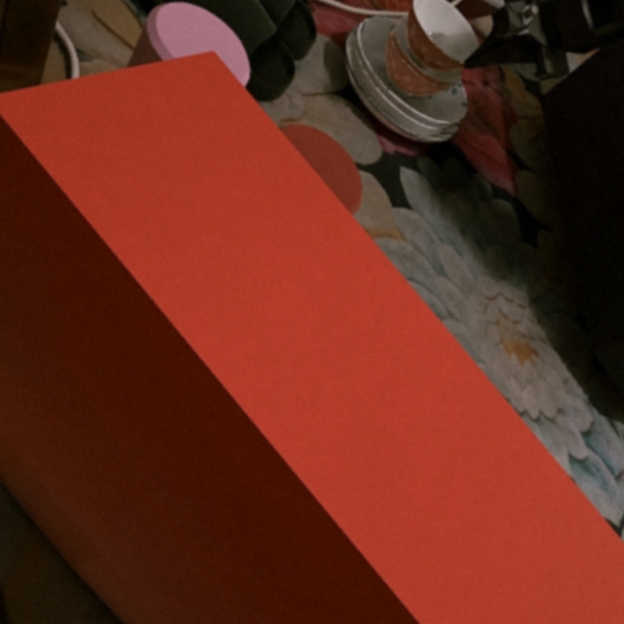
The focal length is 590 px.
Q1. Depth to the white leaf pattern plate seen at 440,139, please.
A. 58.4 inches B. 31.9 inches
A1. B

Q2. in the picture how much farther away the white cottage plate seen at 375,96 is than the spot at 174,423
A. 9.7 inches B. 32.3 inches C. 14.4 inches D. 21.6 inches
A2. D

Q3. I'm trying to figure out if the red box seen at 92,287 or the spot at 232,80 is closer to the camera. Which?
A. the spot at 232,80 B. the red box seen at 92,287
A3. B

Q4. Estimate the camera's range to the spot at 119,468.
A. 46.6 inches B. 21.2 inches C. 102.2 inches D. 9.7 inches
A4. D

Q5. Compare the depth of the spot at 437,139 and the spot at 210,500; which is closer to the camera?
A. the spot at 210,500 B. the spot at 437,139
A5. A

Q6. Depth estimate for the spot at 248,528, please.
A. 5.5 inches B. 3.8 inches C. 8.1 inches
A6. C

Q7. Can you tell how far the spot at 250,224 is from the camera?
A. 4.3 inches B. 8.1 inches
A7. B

